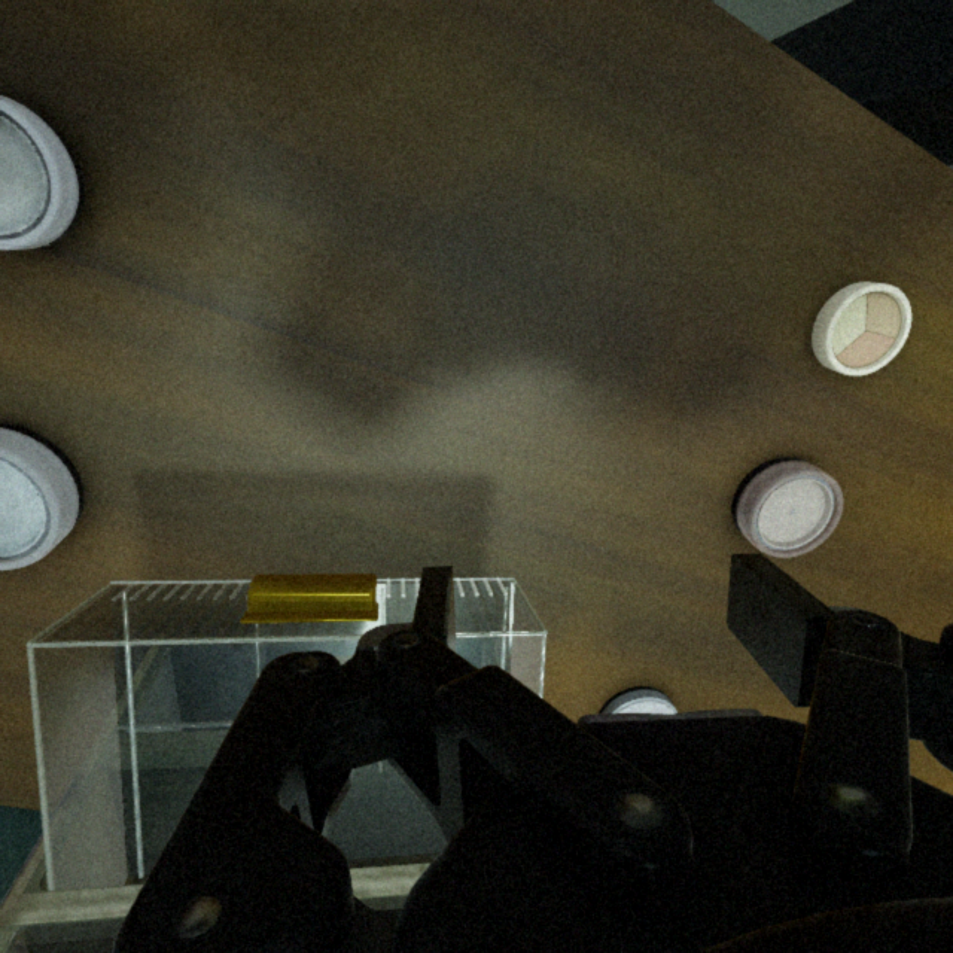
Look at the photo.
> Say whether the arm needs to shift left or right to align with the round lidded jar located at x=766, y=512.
Relative to the end effector, the round lidded jar located at x=766, y=512 falls on the right.
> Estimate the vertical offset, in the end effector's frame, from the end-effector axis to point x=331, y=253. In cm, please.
For the arm to point straight at point x=331, y=253, its up/down shift in the tool frame is 10.4 centimeters up.
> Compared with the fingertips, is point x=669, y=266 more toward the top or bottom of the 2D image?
Point x=669, y=266 is closer to the top edge than the fingertips.
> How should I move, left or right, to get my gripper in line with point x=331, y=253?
From the hand's current position, point x=331, y=253 is to the left.
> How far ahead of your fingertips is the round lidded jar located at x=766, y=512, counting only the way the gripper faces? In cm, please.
The fingertips would draw even with the round lidded jar located at x=766, y=512 after a forward move of 17.3 centimeters.
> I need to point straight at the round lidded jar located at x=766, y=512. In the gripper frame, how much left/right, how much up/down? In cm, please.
The in-plane displacement from the gripper axis to the round lidded jar located at x=766, y=512 amounts to 14.4 centimeters to the right and 3.8 centimeters down.
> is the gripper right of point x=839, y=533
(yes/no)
no
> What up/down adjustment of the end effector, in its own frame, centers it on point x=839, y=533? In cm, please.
The TCP, moving up or down in gripper coordinates to center on point x=839, y=533, needs to go 6.3 centimeters down.
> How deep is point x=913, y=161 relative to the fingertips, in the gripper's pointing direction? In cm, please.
In the gripper's forward direction, the gap from the tips to point x=913, y=161 measures 16.9 centimeters.
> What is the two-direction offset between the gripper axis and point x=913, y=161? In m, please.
In the gripper's own frame, pointing the fingers straight at point x=913, y=161 calls for a shift of 0.192 meters to the right and 0.151 meters up.
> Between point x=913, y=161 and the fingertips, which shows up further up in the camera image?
In the camera image, point x=913, y=161 appears further up.
